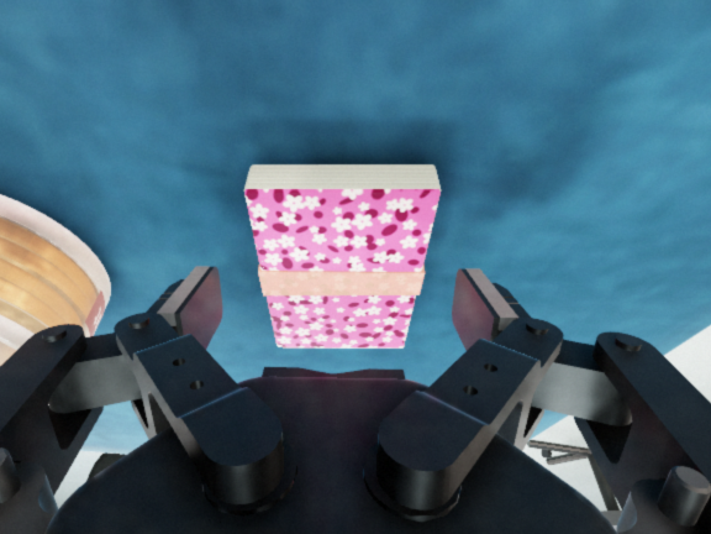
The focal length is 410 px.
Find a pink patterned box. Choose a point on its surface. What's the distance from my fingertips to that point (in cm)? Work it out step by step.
Where the fingertips would meet: pixel (336, 284), depth ≈ 15.6 cm
Pink patterned box: pixel (306, 218), depth ≈ 13.1 cm
Ahead = object depth - fingertip depth = 13.1 - 15.6 = -2.5 cm
Right of the fingertips ≈ -1.0 cm
Down from the fingertips ≈ -2.2 cm
Straight-line distance = √(ahead² + right² + down²) = √((-2.5)² + (-1.0)² + (-2.2)²) = 3.5 cm
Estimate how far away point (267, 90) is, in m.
0.115
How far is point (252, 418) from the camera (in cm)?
6.5
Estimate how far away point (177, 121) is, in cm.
12.3
